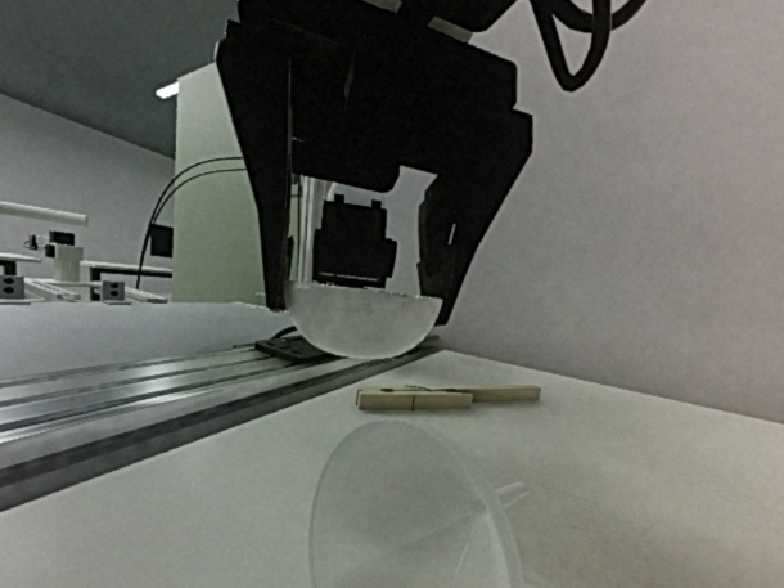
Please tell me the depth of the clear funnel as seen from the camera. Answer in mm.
89 mm.
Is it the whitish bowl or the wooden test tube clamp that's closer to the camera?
The whitish bowl.
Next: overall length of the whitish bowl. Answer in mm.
51 mm.
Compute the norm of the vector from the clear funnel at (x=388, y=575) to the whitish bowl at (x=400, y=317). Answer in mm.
78 mm.
